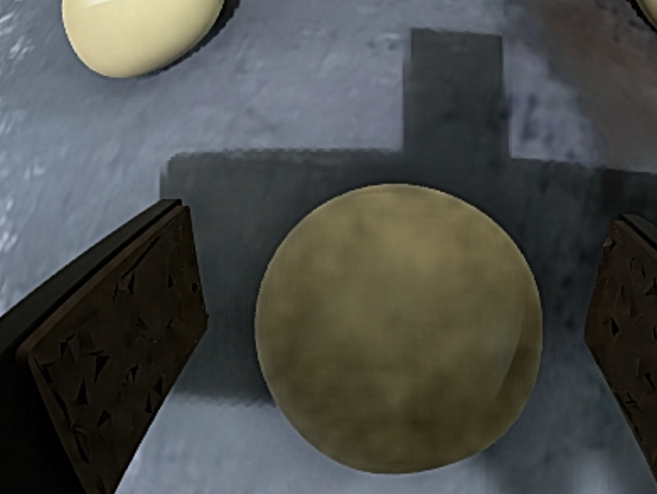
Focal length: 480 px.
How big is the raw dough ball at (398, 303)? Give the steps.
Actual size ≈ 5.3 cm
Endpoints: (398, 183), (398, 475)
Size in pixels = 475 − 183 = 292 px
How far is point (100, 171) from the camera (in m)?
0.121
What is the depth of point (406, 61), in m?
0.129
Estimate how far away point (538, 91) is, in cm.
12.7
